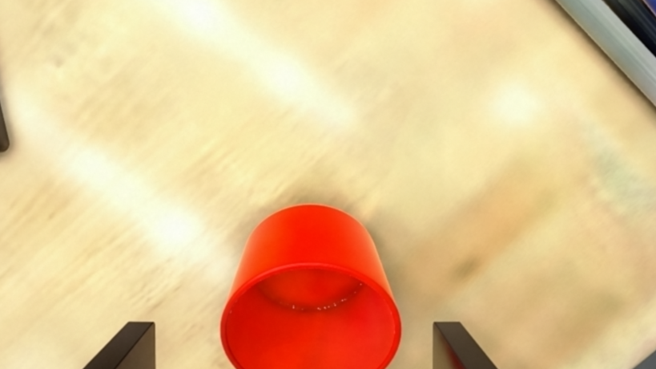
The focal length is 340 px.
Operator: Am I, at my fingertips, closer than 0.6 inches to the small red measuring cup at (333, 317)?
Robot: no
